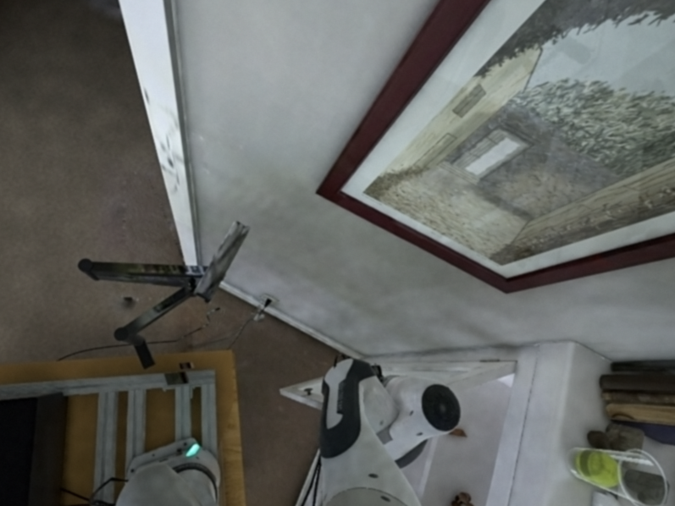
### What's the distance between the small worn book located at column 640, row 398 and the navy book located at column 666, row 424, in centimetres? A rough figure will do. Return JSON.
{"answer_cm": 5}

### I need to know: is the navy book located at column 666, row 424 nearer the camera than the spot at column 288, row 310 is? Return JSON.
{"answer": true}

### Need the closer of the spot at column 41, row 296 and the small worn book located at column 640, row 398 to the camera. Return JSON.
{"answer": "small worn book located at column 640, row 398"}

